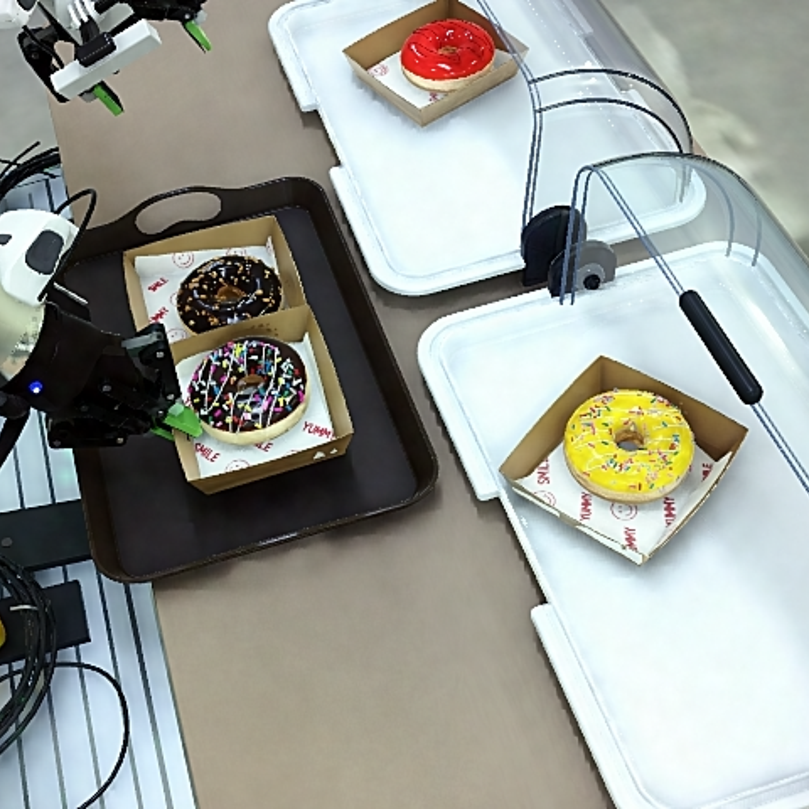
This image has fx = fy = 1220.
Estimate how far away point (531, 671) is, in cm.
85.3
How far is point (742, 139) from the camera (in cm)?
246.9
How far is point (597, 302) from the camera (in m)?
1.03
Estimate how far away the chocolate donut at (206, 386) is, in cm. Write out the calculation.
Real span ≈ 9.4 cm
Edge pixels: (197, 417), (304, 363)
Apparent span = sqrt((304 - 197)^2 + (417 - 363)^2) = 120 px
Depth = focal length * real span / apparent span = 1220 * 9.4 / 120 = 95.6 cm
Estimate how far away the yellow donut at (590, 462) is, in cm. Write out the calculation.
Real span ≈ 9.3 cm
Edge pixels: (564, 438), (692, 455)
Apparent span = sqrt((692 - 564)^2 + (455 - 438)^2) = 129 px
Depth = focal length * real span / apparent span = 1220 * 9.3 / 129 = 88.0 cm
